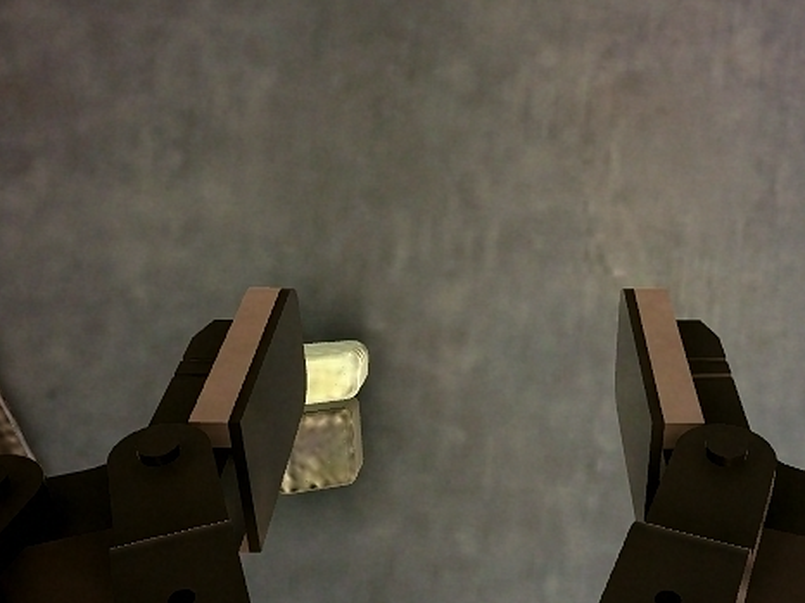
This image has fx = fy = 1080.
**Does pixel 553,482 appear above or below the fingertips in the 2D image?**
In the 2D image, pixel 553,482 is below the fingertips.

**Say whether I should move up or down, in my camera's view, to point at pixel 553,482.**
Down in the wrist-cam view.

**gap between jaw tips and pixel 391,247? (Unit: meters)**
It's 0.128 meters.

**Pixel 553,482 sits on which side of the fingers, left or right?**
Hmm, right.

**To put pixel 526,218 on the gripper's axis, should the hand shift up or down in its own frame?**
Shift down.

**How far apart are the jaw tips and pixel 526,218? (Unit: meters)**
approx 0.127 meters

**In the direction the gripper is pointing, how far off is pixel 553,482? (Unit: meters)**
Pixel 553,482: 0.092 meters.

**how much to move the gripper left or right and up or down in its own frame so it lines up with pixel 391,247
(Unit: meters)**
It's 0.024 meters left and 0.044 meters down.

